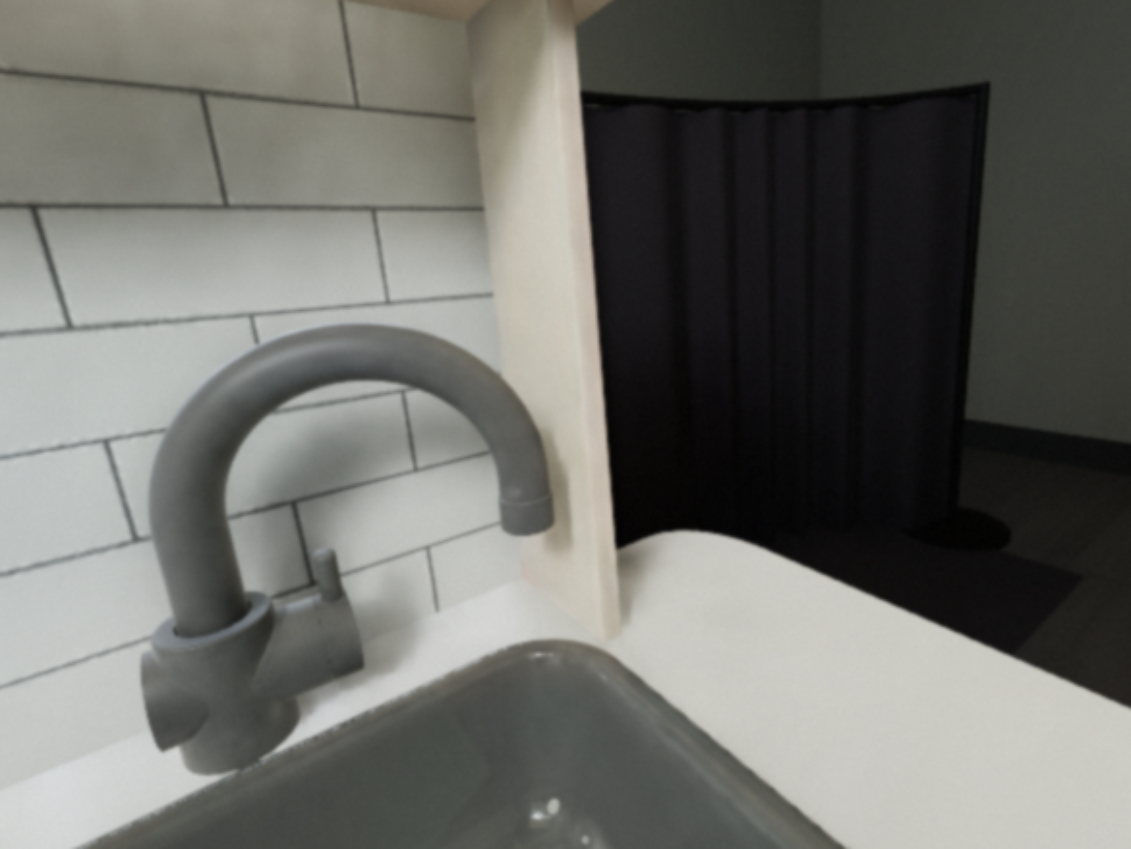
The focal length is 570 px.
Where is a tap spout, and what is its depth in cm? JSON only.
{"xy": [490, 407], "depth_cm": 20.1}
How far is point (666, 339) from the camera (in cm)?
123.4
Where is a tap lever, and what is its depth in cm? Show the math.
Position in the image: (333, 602)
Endpoints: (319, 550), (350, 674)
Size in the image = √((350 − 319)² + (674 − 550)²) = 128 px
Physical size ≈ 4.7 cm
Depth = focal length × physical size / size in the image = 570 × 4.7 / 128 = 20.9 cm
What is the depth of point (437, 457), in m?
0.262
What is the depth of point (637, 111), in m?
1.125
